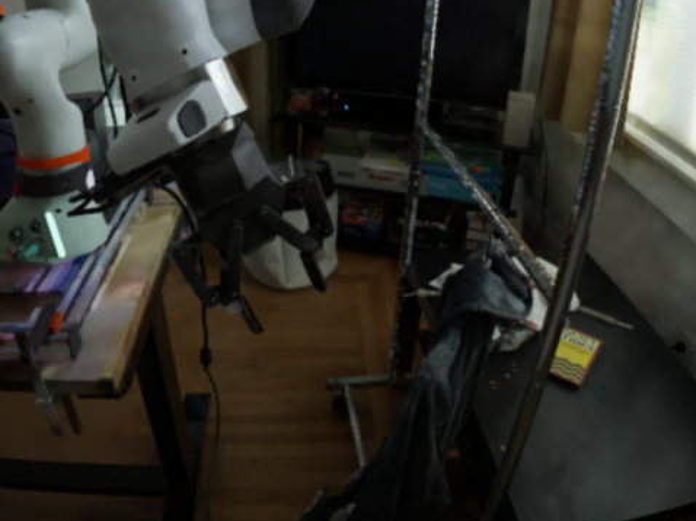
depth from camera for the dark garment at (415, 447)
A rough figure will do. Use a full sentence. -> Measured from the camera, the dark garment at (415, 447) is 77 centimetres away.
depth from camera for the clothes rack at (578, 232)
A rough figure will do. Use a full sentence. -> Measured from the camera, the clothes rack at (578, 232) is 56 centimetres away.
depth from camera for the surface at (339, 120)
A rough figure will do. Use a full sentence. -> Measured from the camera, the surface at (339, 120) is 227 centimetres away.
depth from camera for the surface at (433, 44)
A rough figure will do. Use a full sentence. -> Measured from the camera, the surface at (433, 44) is 112 centimetres away.
depth from camera for the surface at (399, 64)
A rough figure will do. Use a full sentence. -> Measured from the camera, the surface at (399, 64) is 222 centimetres away.
depth from camera for the surface at (140, 502)
A rough figure will do. Use a full sentence. -> Measured from the camera, the surface at (140, 502) is 130 centimetres away.
How far away does the surface at (146, 396) sit from the point where this was shot? A rough figure will do. Use a full sentence. -> The surface at (146, 396) lies at roughly 103 centimetres from the camera.
